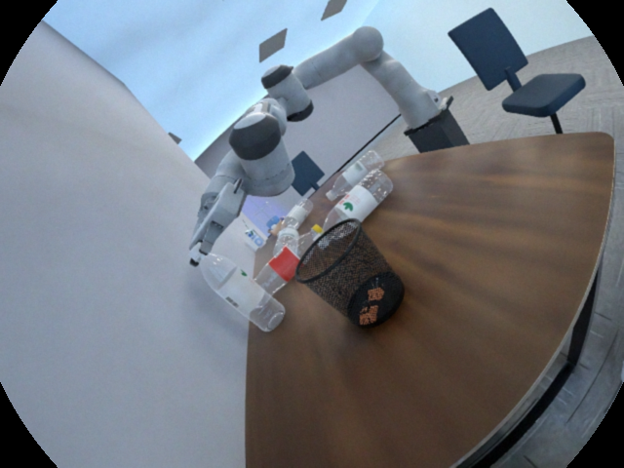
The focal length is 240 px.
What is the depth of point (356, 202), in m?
0.470
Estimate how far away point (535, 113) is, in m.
0.641
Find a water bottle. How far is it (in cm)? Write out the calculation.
Location: (366, 198)
Opposite edges: (345, 196), (365, 217)
Span in the image = sqrt((365 - 345)^2 + (217 - 196)^2) = 29 px
True span: about 5.9 cm
Depth = focal length * true span / span in the image = 240 * 5.9 / 29 = 48.8 cm
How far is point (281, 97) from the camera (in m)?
0.654
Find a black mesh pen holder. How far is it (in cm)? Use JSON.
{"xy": [396, 302], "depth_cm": 23.8}
